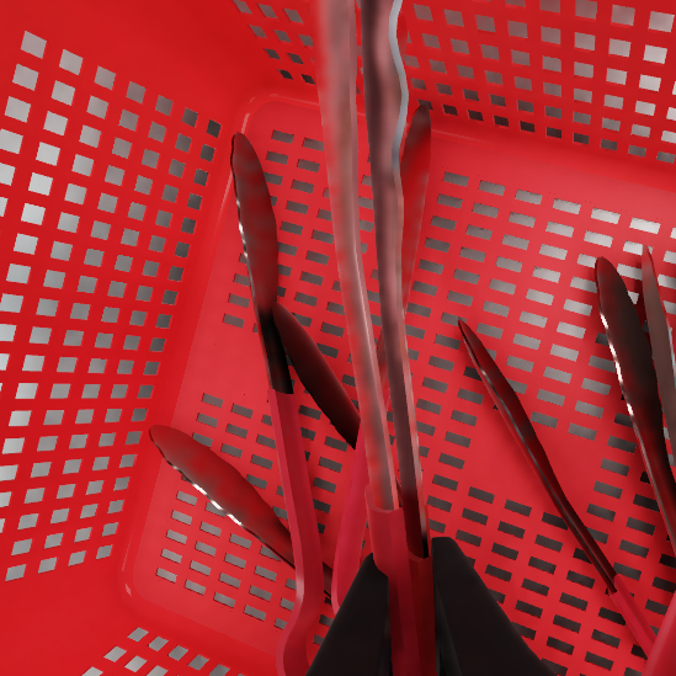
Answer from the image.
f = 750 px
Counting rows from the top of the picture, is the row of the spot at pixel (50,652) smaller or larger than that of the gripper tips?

larger

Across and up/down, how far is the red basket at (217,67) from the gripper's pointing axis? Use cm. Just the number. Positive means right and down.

-7, -4

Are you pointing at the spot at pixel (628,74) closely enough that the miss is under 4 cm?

nope

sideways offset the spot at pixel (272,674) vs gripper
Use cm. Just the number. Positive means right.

-6

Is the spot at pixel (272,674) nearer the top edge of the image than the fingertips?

nope

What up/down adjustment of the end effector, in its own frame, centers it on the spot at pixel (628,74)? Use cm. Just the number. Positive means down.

-5

